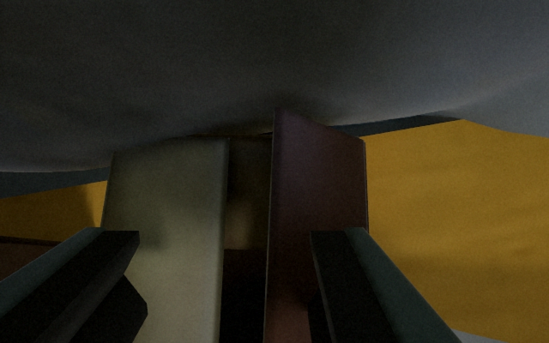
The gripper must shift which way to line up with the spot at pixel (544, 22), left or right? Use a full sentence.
From the hand's current position, the spot at pixel (544, 22) is to the right.
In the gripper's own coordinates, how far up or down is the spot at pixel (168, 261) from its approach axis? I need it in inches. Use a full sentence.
The gripper's vertical error to the spot at pixel (168, 261), expressed in its own frame, is 0.4 inches down.
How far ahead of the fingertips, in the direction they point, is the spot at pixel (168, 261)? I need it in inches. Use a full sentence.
The forward distance from the fingertips along the approach axis to the spot at pixel (168, 261) is 0.9 inches.
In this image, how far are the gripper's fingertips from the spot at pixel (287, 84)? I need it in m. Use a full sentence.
The distance separating the spot at pixel (287, 84) from the fingertips is 0.049 meters.
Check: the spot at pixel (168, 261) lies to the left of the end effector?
Yes
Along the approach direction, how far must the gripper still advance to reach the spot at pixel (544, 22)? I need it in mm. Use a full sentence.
To be level with the spot at pixel (544, 22), the gripper must still advance 6 millimeters.
